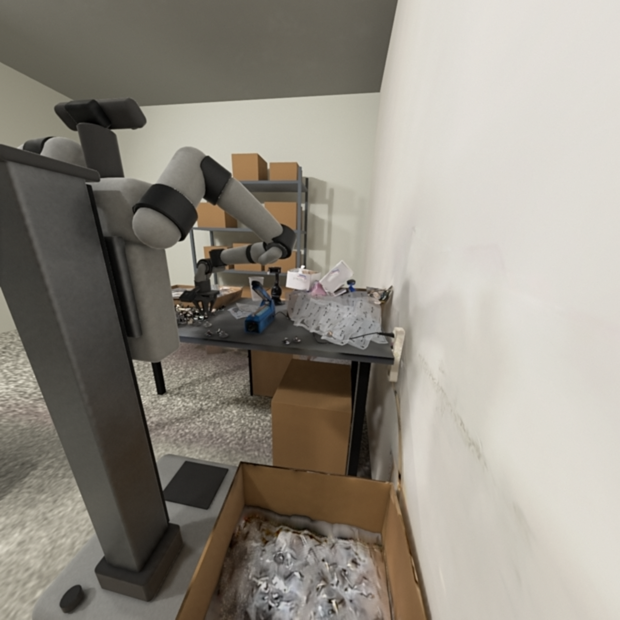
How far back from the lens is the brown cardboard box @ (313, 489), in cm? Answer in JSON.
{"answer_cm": 65.7}
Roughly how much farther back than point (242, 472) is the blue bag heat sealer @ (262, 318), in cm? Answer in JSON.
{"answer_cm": 19.5}
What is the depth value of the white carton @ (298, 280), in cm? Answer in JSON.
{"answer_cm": 111.0}
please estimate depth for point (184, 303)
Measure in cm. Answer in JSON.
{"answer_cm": 109.8}
